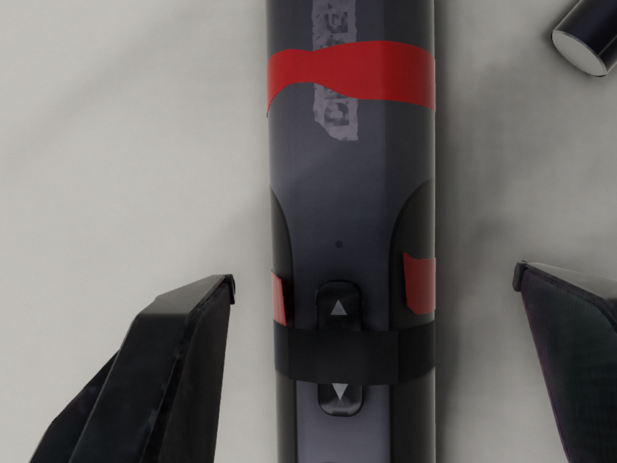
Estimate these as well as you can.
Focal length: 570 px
Is the point at (123, 328) at less than 0.3 meters from the camera?
A. Yes
B. No
A.
What distance is the point at (340, 294) from the camera at?
A. 0.321 meters
B. 0.181 meters
C. 0.103 meters
D. 0.567 meters
C.
Does the point at (224, 138) fall at a range of less than 0.078 meters from the camera?
A. Yes
B. No
B.
Work out how far the point at (399, 357) is from the camera's viewpoint.
A. 0.048 meters
B. 0.104 meters
B.
